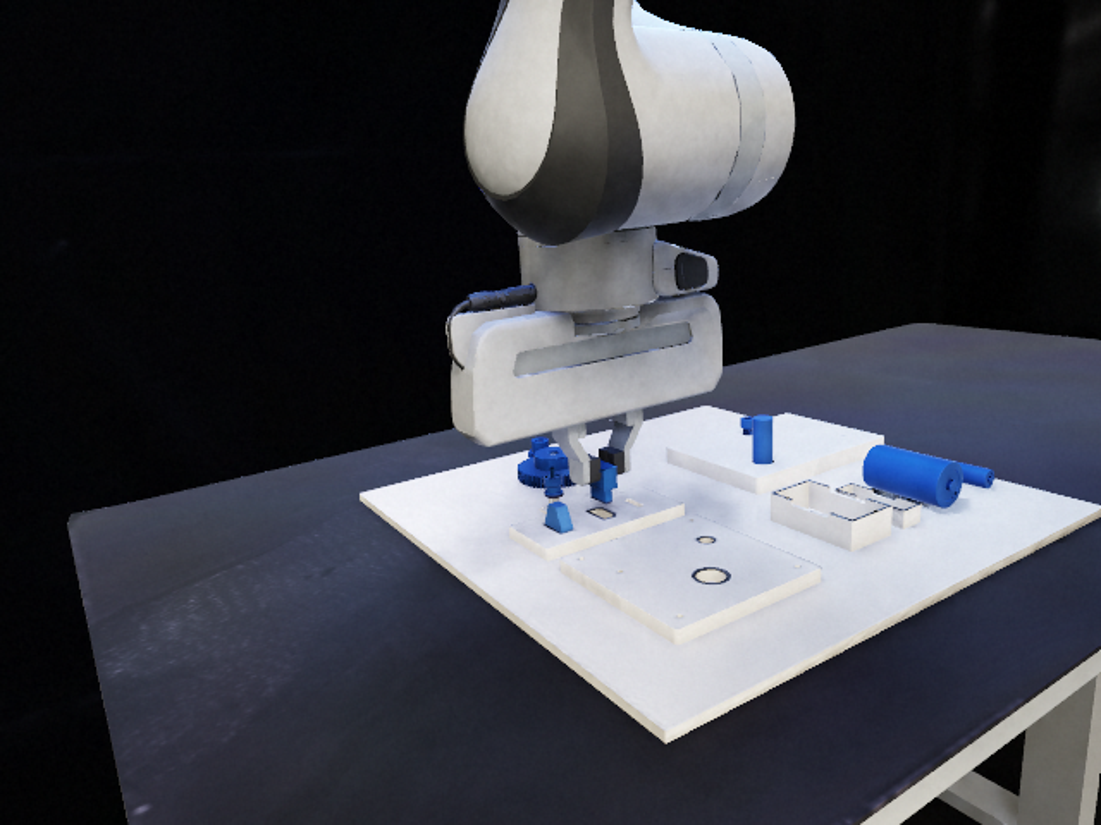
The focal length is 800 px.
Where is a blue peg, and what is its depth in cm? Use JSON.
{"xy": [759, 440], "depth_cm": 62.1}
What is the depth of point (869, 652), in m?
0.404
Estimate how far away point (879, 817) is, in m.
0.319
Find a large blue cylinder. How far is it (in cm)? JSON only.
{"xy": [888, 473], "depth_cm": 57.1}
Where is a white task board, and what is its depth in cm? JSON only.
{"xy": [637, 600], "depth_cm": 43.9}
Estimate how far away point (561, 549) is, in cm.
51.8
